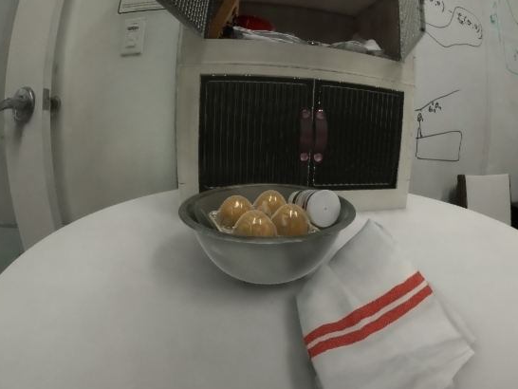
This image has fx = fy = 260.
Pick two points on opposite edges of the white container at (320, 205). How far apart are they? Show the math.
Real size ≈ 5.9 cm
Opposite edges: (301, 190), (336, 219)
Size in the image = √((336 − 301)² + (219 − 190)²) = 45 px
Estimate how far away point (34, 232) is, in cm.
48.8
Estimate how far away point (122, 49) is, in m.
0.575
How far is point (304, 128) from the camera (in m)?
0.437
